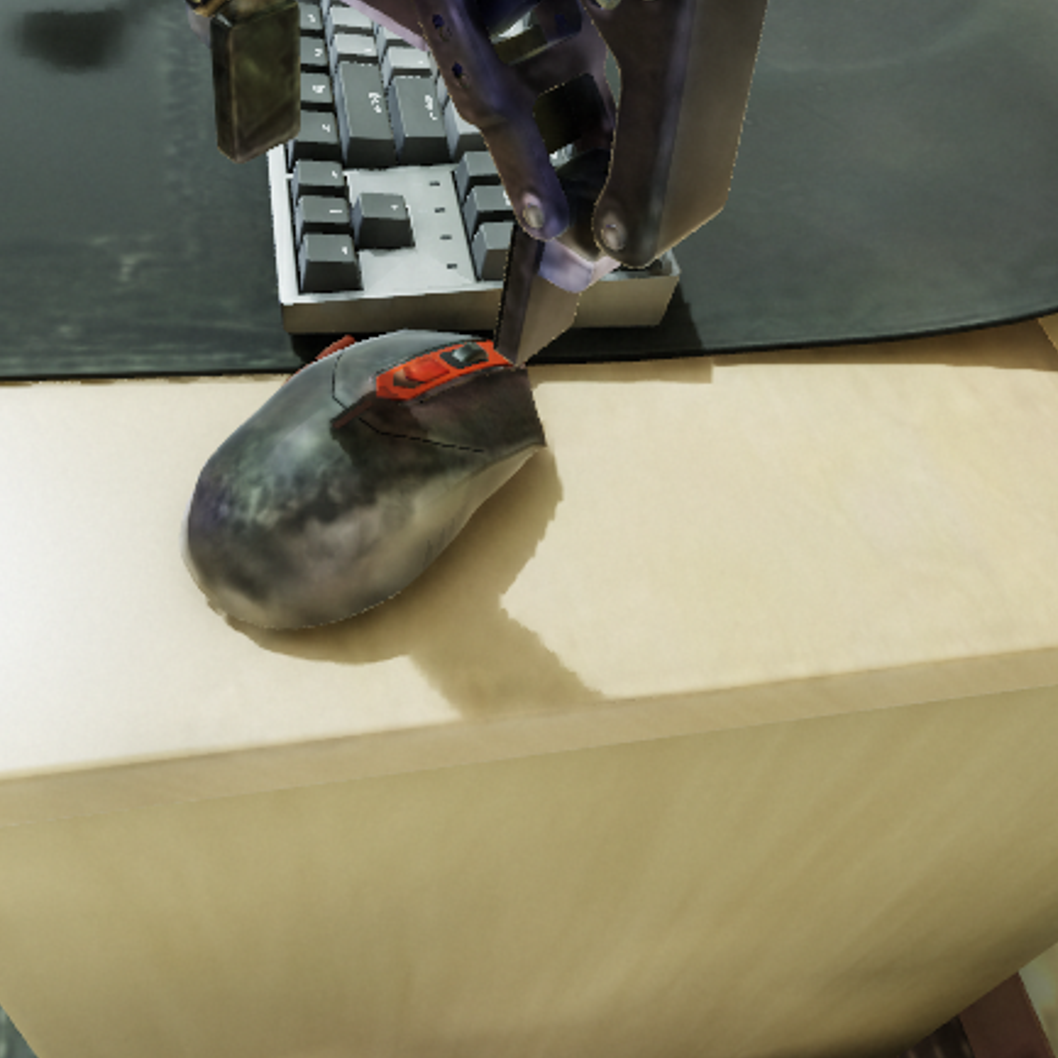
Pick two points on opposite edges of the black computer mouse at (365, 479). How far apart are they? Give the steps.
Actual size ~ 6.5 cm
Opposite edges: (277, 391), (439, 553)
Apparent size = sqrt((439 - 277)**2 + (553 - 391)**2) = 229 px
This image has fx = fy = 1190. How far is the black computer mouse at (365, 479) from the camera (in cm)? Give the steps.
Depth = focal length * actual size / apparent size = 1190 * 6.5 / 229 = 33.8 cm
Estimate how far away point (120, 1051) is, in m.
0.531
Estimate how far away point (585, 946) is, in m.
0.557
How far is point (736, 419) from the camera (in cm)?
40.2
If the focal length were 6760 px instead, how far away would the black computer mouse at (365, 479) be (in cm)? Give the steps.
Depth = focal length * actual size / apparent size = 6760 * 6.5 / 229 = 191.9 cm
